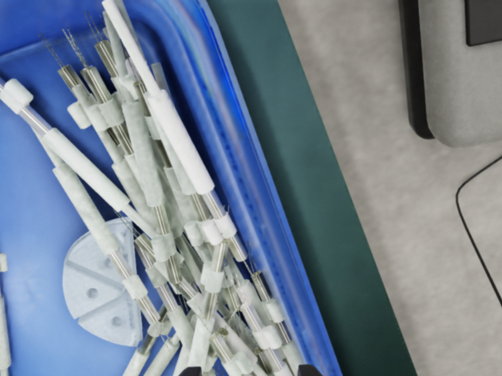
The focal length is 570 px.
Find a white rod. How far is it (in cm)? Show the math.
Pixel: (148, 165)
Edge pixels: (128, 90), (172, 284)
Apparent size = √((172 − 128)² + (284 − 90)²) = 199 px
Actual size ≈ 5.1 cm
Distance from the camera = focal length × actual size ÷ apparent size = 570 × 5.1 ÷ 199 = 14.6 cm
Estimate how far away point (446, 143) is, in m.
0.734
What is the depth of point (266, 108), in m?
0.155
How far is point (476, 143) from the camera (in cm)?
72.7
